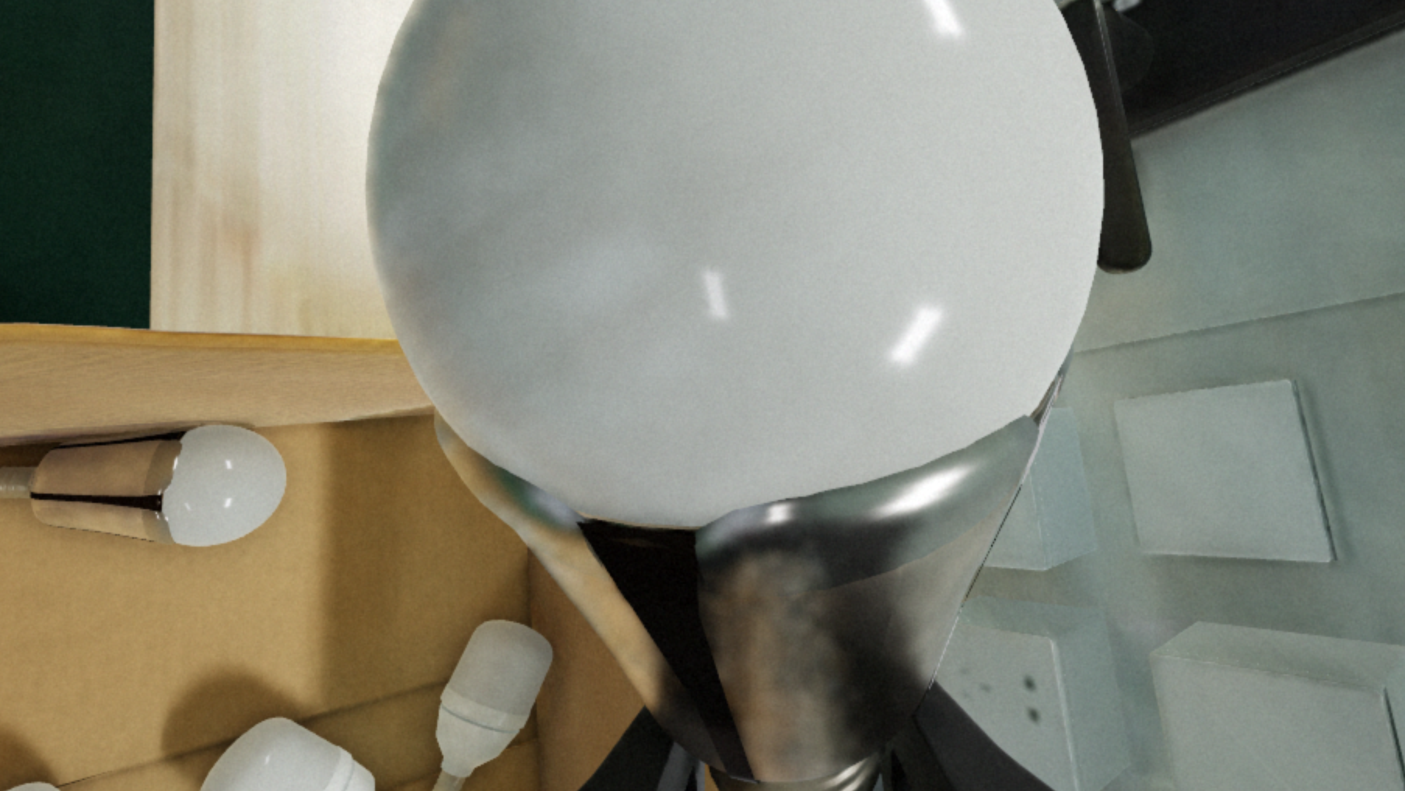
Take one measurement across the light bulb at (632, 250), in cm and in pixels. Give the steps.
Real size ≈ 4.7 cm
Endpoints: (368, 131), (1042, 437)
Size in pixels = √((1042 − 368)² + (437 − 131)²) = 740 px
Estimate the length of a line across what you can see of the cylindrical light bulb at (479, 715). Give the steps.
Real size ≈ 4.8 cm
Endpoints: (440, 696), (516, 734)
Size in pixels = √((516 − 440)² + (734 − 696)²) = 85 px
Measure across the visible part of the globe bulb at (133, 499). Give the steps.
Real size ≈ 4.7 cm
Endpoints: (133, 434), (133, 538)
Size in pixels = 538 − 434 = 104 px
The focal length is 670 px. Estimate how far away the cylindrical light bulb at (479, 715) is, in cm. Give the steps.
Distance = focal length × real size ÷ size in pixels = 670 × 4.8 ÷ 85 = 37.8 cm
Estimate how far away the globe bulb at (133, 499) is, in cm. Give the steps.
Distance = focal length × real size ÷ size in pixels = 670 × 4.7 ÷ 104 = 30.3 cm
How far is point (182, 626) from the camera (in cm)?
33.4
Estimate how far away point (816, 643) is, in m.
0.051
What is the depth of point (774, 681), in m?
0.055
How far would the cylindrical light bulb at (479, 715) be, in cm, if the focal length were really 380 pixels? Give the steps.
Distance = focal length × real size ÷ size in pixels = 380 × 4.8 ÷ 85 = 21.5 cm
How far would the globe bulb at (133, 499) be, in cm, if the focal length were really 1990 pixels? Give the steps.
Distance = focal length × real size ÷ size in pixels = 1990 × 4.7 ÷ 104 = 89.9 cm
